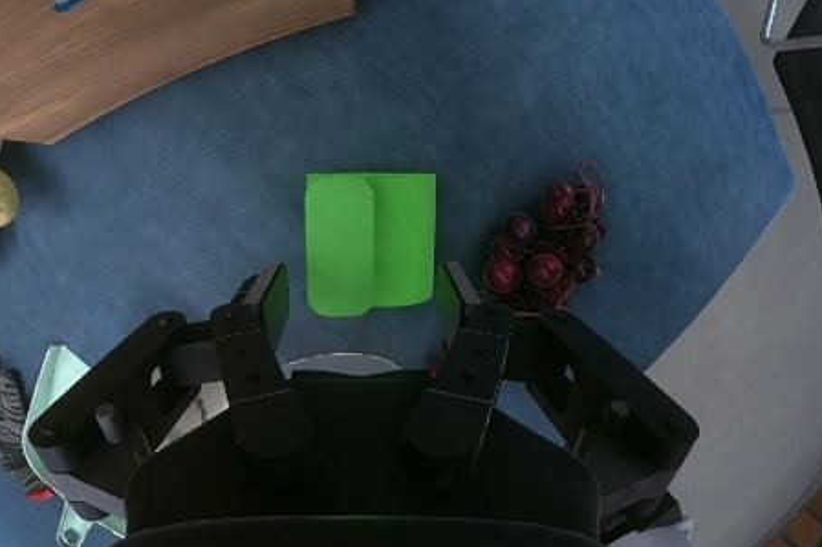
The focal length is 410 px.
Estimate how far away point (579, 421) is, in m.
0.086
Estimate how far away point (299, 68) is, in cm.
20.4
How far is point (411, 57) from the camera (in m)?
0.206
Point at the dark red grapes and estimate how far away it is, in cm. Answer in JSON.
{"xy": [573, 258], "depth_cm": 20.7}
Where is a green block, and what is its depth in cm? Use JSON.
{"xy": [394, 231], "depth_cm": 18.3}
